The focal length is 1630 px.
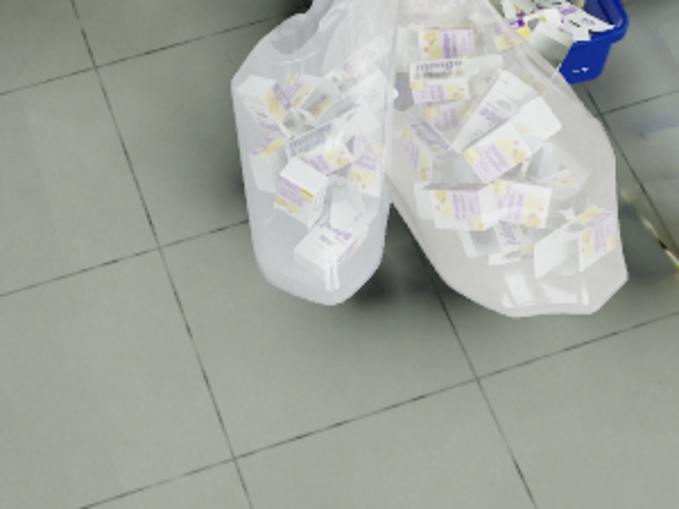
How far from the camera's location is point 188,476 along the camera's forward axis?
96.33 inches

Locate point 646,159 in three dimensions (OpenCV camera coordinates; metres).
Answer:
(0.516, -0.161, 2.791)

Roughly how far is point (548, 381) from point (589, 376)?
0.064m

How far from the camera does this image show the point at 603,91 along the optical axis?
2.865 metres

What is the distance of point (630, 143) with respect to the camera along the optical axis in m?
2.807

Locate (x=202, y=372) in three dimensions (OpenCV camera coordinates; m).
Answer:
(-0.214, 0.183, 2.541)

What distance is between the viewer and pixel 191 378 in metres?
2.533

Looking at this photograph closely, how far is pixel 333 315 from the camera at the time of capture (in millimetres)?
2604

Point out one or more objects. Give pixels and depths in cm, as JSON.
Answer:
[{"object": "clear plastic bag", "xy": [336, 73], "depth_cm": 250.6}]

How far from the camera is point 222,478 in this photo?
244.7 centimetres

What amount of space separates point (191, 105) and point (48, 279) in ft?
1.369

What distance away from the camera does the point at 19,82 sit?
111.32 inches

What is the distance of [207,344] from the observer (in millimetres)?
2566
